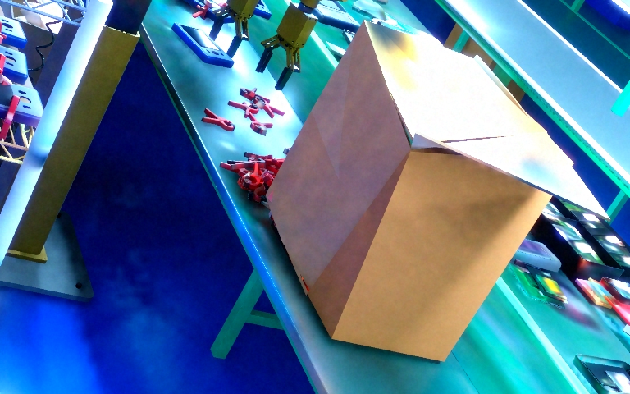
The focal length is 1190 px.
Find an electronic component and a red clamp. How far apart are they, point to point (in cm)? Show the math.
Electronic component: pixel (540, 281), depth: about 312.5 cm
Red clamp: pixel (228, 127), depth: about 301.4 cm
Gap across the image: about 90.1 cm
Depth gap = 312.5 - 301.4 = 11.1 cm
Distance = sqrt(gap across the image^2 + depth gap^2) = sqrt(90.1^2 + 11.1^2) = 90.8 cm
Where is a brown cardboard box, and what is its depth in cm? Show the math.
Position in the image: (394, 282)
Opposite edges: (298, 278), (514, 98)
Apparent span = sqrt((514 - 298)^2 + (278 - 98)^2) = 281 px
Actual span: about 58.2 cm
Depth = focal length * actual span / apparent span = 1190 * 58.2 / 281 = 246.5 cm
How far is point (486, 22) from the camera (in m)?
3.074
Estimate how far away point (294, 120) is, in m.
3.325
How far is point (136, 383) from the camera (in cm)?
310.2
